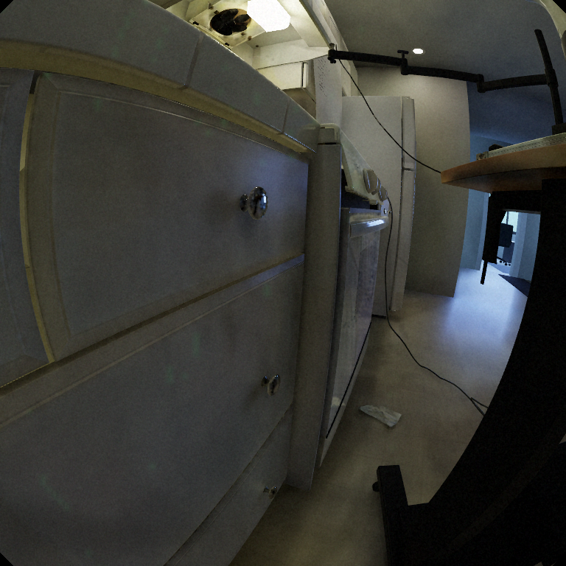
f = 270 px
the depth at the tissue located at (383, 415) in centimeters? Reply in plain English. Somewhere near 95.0 cm.
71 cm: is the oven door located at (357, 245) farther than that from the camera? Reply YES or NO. NO
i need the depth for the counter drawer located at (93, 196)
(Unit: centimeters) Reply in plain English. About 11.3 cm.
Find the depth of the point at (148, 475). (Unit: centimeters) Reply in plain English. About 16.4 cm.
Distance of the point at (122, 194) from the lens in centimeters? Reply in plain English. 13.0 cm from the camera.
